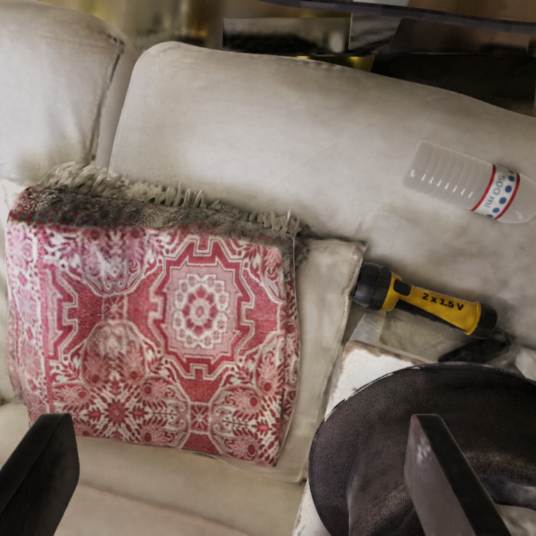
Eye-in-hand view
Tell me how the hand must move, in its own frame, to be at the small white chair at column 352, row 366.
10.2 cm to the right, 16.9 cm down and 30.1 cm forward
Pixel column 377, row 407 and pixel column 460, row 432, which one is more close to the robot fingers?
Pixel column 460, row 432
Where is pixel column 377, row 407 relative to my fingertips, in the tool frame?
12.2 cm to the right, 19.9 cm down and 27.4 cm forward
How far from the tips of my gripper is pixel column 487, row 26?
41.3 cm
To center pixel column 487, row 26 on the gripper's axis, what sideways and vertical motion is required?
20.1 cm to the right and 14.7 cm up
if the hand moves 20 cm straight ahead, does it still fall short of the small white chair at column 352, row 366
Yes
